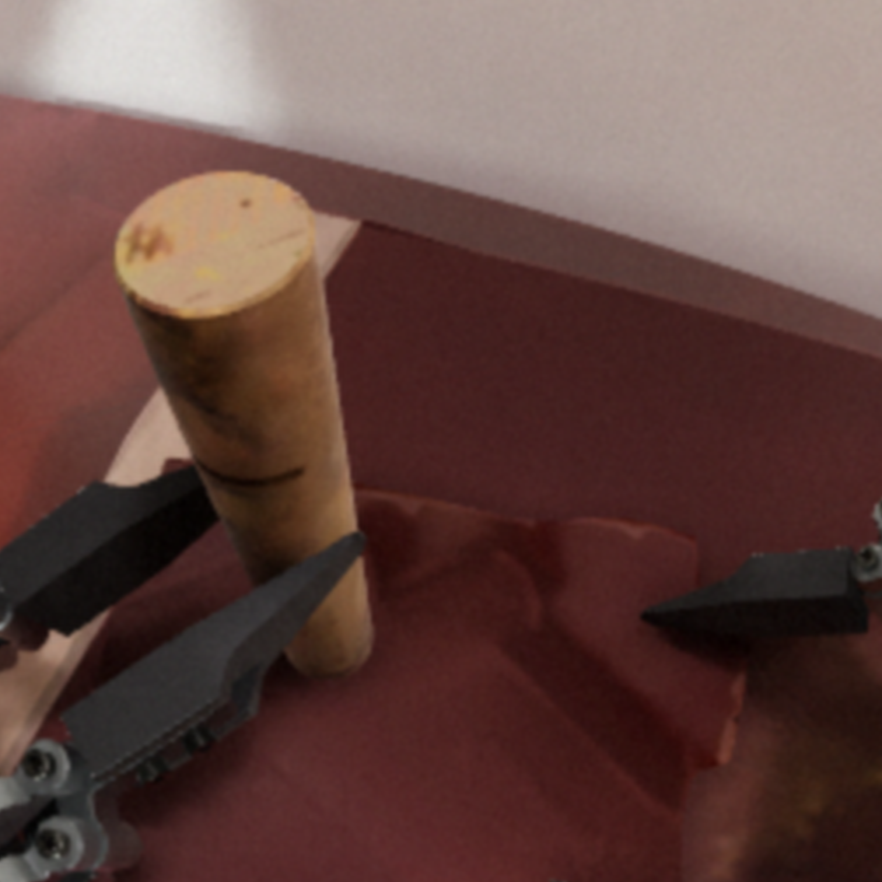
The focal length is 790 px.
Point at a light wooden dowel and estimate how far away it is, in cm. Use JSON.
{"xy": [208, 334], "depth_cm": 8.2}
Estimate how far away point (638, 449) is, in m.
0.230
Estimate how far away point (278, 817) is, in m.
0.168
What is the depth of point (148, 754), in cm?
11.4
